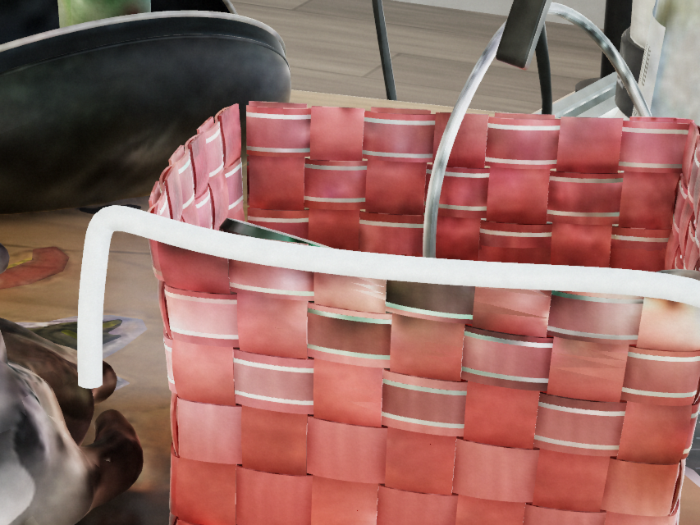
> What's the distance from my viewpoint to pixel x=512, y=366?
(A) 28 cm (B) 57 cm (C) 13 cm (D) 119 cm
B
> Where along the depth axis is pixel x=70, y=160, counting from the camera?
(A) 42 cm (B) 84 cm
B
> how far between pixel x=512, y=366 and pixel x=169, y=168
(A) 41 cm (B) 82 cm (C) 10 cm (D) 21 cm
C
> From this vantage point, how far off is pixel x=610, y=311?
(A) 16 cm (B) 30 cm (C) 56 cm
C
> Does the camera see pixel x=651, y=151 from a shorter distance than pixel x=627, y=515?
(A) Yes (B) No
B
